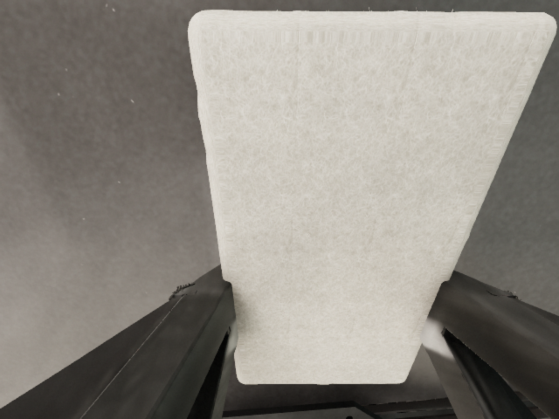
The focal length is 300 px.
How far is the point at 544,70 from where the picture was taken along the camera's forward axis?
141mm

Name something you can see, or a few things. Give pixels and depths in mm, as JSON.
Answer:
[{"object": "white sponge", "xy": [362, 245], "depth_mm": 67}]

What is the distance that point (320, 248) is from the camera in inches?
2.65

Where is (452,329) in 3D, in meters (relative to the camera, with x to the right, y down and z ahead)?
(0.041, 0.029, 0.071)

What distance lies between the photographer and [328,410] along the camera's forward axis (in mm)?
162

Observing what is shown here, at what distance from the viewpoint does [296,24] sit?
0.04 m

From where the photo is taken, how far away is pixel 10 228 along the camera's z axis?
0.17 metres

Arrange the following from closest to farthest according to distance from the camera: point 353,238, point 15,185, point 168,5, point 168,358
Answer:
point 168,358
point 353,238
point 168,5
point 15,185

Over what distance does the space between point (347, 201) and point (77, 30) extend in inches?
6.06

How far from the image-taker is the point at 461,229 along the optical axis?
0.212ft

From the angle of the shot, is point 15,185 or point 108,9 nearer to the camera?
point 108,9

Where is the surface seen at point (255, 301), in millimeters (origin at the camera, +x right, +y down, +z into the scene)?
(-6, 24, 77)

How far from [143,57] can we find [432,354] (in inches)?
6.41

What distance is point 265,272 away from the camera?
0.234ft

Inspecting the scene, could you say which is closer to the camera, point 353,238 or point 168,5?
point 353,238

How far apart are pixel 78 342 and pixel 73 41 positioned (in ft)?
0.61

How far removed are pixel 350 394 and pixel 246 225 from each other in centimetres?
21.2

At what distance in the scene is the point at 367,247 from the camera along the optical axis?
6.7cm
